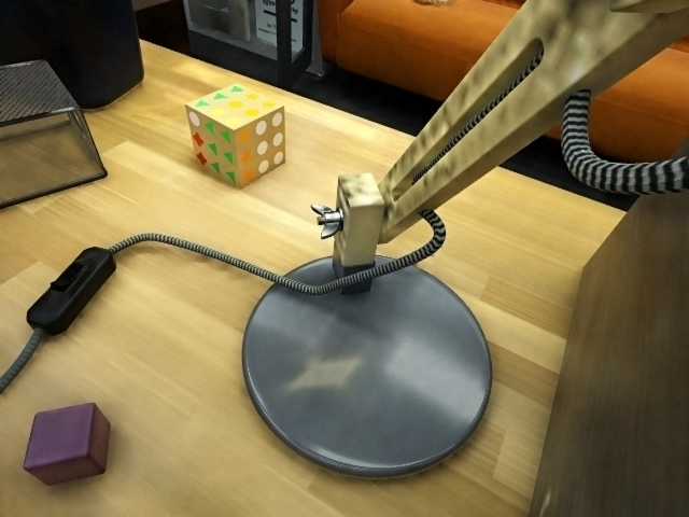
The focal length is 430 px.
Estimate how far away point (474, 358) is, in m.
0.255
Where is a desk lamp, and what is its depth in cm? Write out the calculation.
Pixel: (418, 402)
Edge pixels: (247, 391), (490, 360)
Apparent size = √((490 − 247)² + (391 − 360)²) = 245 px
Physical size ≈ 14.2 cm
Depth = focal length × physical size ÷ apparent size = 430 × 14.2 ÷ 245 = 24.9 cm
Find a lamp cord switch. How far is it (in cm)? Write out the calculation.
Pixel: (79, 280)
Edge pixels: (40, 328), (107, 248)
Apparent size = √((107 − 40)² + (328 − 248)²) = 104 px
Physical size ≈ 6.2 cm
Depth = focal length × physical size ÷ apparent size = 430 × 6.2 ÷ 104 = 25.6 cm
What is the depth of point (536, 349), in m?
0.273
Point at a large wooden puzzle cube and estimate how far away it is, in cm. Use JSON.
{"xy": [249, 133], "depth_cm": 33.3}
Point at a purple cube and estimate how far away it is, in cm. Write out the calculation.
Pixel: (64, 434)
Edge pixels: (59, 408), (73, 480)
Apparent size = √((73 − 59)² + (480 − 408)²) = 73 px
Physical size ≈ 3.4 cm
Depth = focal length × physical size ÷ apparent size = 430 × 3.4 ÷ 73 = 20.0 cm
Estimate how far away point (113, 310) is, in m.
0.267
